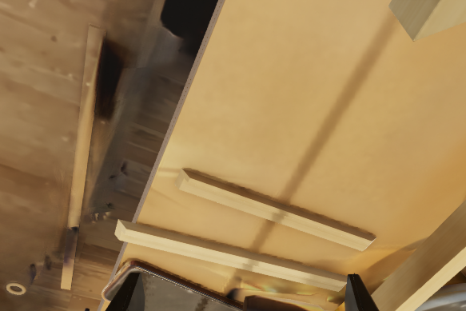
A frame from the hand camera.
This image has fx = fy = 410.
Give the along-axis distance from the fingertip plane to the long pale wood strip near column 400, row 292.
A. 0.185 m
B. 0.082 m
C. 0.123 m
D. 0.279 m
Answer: B
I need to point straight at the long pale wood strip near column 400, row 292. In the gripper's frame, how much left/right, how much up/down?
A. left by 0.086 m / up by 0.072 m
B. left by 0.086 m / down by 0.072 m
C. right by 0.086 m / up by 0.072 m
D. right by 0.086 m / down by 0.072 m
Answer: D
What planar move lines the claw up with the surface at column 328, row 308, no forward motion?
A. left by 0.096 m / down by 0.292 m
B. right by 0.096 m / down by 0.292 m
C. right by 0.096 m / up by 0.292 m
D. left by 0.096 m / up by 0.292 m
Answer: B
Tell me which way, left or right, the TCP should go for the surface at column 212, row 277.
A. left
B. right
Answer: A
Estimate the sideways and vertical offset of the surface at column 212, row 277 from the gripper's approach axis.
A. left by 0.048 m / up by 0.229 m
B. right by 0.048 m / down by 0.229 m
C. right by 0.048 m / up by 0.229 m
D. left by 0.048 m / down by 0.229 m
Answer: D
